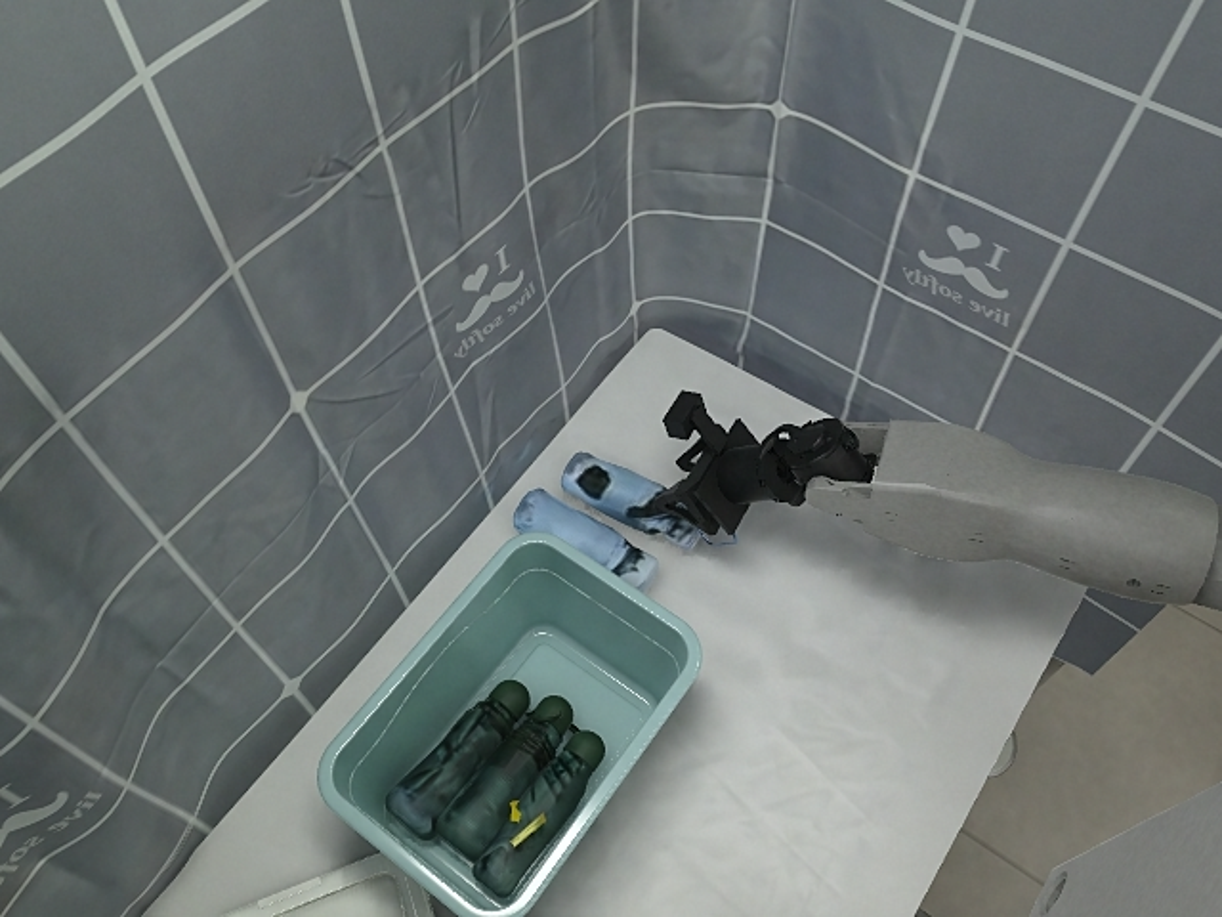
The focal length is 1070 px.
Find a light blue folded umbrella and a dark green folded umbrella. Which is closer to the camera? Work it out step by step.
Light blue folded umbrella: pixel (606, 484), depth ~ 121.0 cm
Dark green folded umbrella: pixel (485, 801), depth ~ 102.5 cm
Comparison: 102.5 < 121.0
Closer: dark green folded umbrella
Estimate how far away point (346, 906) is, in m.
1.010
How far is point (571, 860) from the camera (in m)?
1.047
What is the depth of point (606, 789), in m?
0.908
